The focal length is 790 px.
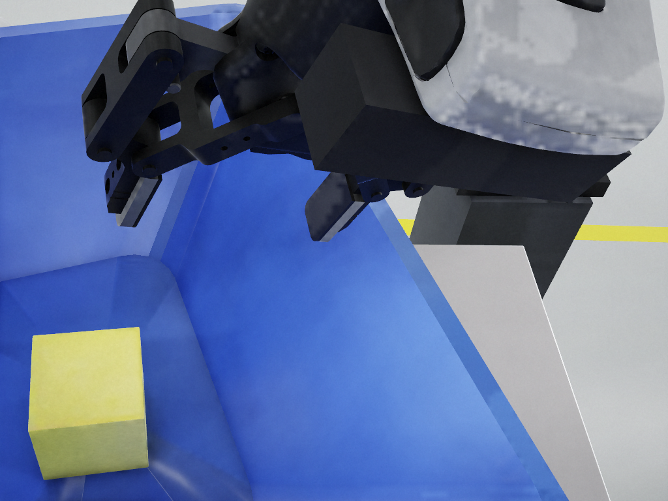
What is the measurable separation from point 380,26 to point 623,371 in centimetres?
165.8

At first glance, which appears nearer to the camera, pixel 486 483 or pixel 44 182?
pixel 486 483

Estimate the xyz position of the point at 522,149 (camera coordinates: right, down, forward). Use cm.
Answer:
(4.9, -2.6, 20.7)

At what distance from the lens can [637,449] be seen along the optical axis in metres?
1.60

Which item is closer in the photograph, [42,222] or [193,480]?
[193,480]

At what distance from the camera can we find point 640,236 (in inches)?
79.31

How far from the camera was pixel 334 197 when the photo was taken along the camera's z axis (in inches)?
13.91

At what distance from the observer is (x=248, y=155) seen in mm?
525

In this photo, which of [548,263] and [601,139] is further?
[548,263]

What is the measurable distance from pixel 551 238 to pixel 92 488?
0.62 meters

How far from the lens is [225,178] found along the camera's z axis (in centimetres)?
53.6

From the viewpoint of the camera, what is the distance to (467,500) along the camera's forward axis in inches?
14.38

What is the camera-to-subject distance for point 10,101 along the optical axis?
50.7 cm

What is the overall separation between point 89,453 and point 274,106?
0.830 ft

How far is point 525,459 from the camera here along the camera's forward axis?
0.35m

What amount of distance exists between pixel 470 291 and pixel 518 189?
1.774 ft

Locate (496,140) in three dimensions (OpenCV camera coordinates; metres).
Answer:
(0.041, -0.028, 0.200)
